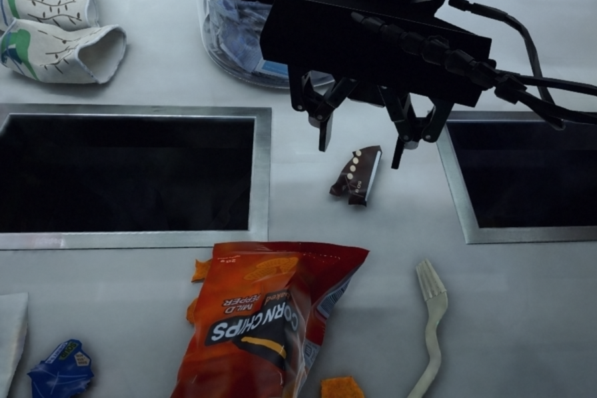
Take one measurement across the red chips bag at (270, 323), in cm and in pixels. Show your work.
True size ~ 10.1 cm
Endpoints: (195, 303), (323, 338)
Size in pixels = sqrt((323 - 195)**2 + (338 - 303)**2) = 133 px
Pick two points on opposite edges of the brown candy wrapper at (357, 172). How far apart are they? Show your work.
True size ~ 3.2 cm
Endpoints: (343, 168), (373, 177)
Size in pixels = sqrt((373 - 343)**2 + (177 - 168)**2) = 31 px
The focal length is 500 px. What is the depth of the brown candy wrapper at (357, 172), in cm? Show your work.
Depth = focal length * true size / size in pixels = 500 * 3.2 / 31 = 51.6 cm
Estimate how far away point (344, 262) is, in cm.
39.5
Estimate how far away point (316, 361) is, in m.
0.385
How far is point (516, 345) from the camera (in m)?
0.408
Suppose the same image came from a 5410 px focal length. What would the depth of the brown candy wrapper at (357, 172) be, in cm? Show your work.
Depth = focal length * true size / size in pixels = 5410 * 3.2 / 31 = 558.5 cm
